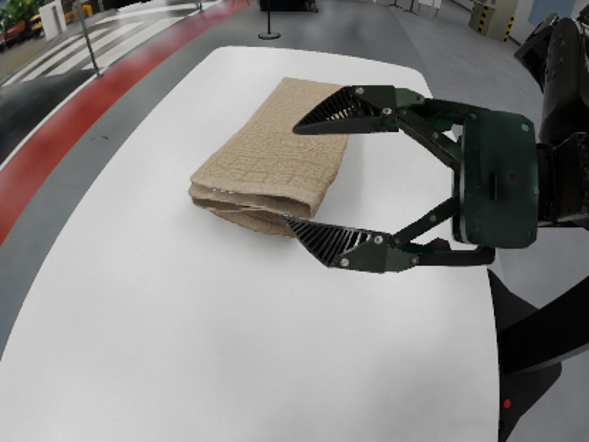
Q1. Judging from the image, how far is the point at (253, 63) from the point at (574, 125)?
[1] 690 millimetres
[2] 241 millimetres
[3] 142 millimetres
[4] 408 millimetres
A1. [1] 690 millimetres

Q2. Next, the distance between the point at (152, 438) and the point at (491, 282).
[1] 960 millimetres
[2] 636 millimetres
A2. [1] 960 millimetres

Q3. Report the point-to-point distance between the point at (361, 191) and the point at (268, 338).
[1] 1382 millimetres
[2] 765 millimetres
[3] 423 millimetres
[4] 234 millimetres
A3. [4] 234 millimetres

